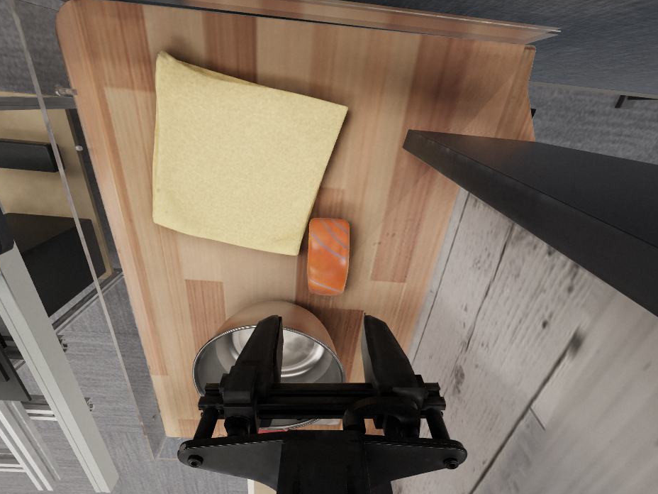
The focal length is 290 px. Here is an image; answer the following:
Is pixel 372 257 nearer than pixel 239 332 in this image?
Yes

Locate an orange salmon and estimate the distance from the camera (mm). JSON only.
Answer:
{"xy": [327, 279], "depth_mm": 202}

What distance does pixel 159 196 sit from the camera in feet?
0.62

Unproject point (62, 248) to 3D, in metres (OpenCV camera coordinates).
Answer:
(-0.608, 0.005, 0.644)

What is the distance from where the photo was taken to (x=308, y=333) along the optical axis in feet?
0.67

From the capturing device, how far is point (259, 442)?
0.309ft

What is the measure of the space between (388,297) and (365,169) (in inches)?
4.20

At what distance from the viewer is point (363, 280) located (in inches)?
9.21

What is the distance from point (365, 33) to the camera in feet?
0.54

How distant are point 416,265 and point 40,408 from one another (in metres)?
0.47

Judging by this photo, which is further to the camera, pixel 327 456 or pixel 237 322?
pixel 237 322

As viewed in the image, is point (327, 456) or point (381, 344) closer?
point (327, 456)

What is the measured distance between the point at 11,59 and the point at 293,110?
918 millimetres

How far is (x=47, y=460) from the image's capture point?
1.197 ft

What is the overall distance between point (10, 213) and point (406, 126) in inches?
39.25

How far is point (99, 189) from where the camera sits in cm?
19.5

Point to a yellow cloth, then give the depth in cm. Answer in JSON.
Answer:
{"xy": [259, 166], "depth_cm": 18.5}

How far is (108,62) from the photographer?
0.16 metres

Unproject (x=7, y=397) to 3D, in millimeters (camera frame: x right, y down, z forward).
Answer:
(-335, 157, 287)
